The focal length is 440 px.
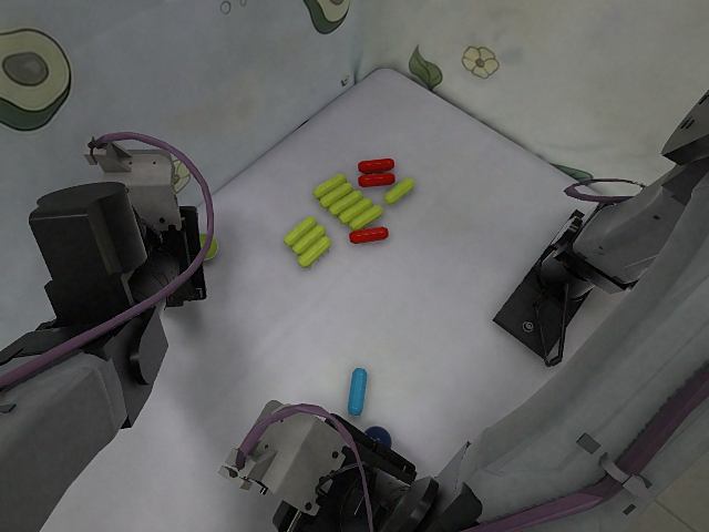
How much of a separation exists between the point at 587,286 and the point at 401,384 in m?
0.243

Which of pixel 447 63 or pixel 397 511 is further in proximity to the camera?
pixel 447 63

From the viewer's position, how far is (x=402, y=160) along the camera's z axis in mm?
649

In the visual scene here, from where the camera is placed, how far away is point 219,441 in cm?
47.8

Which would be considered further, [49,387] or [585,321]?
[585,321]

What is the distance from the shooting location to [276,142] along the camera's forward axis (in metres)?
0.647

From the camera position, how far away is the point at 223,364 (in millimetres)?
514

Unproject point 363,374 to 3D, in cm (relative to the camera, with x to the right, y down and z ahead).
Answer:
(1.1, 12.3, 49.9)

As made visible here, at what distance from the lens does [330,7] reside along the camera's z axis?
55.3 cm

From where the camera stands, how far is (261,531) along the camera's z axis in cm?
44.5

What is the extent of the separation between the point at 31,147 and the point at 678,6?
626mm

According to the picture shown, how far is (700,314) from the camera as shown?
0.153 metres

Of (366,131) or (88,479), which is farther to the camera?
(366,131)

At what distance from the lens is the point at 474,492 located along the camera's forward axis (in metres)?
0.189

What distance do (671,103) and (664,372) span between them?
48.2 centimetres

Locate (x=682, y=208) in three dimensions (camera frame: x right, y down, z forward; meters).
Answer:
(0.192, -0.033, 0.256)

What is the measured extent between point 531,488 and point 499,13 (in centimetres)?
57.9
